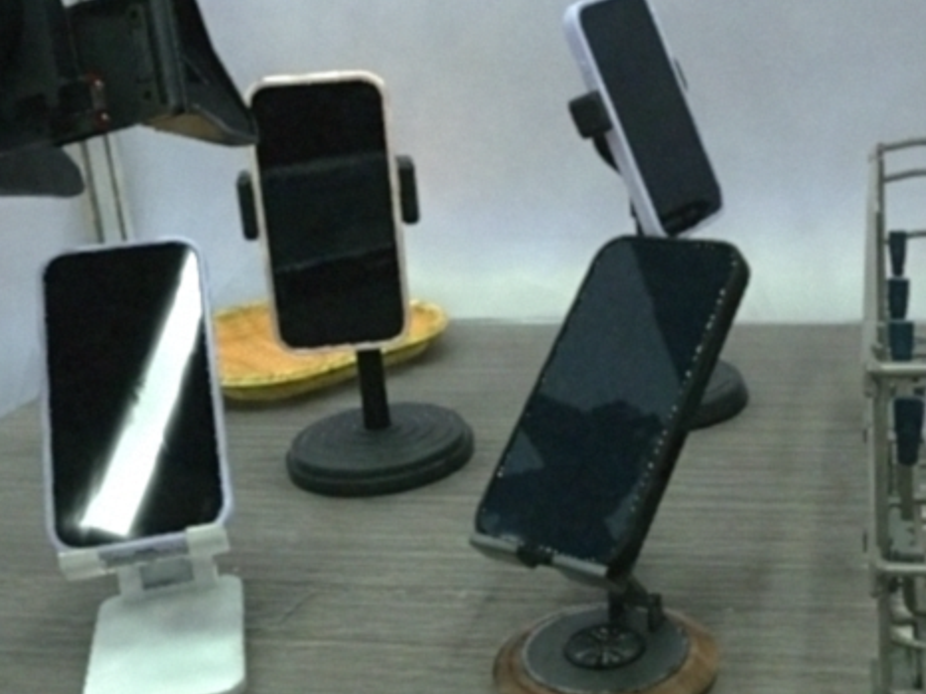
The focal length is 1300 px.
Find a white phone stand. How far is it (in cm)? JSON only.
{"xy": [157, 627], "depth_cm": 59.6}
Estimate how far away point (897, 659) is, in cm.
47.4
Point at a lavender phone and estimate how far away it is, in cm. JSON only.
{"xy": [128, 325], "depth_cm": 59.6}
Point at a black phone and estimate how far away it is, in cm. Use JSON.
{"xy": [601, 490], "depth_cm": 50.5}
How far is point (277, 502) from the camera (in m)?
0.744
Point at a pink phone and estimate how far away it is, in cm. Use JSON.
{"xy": [352, 201], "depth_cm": 69.9}
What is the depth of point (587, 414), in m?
0.529
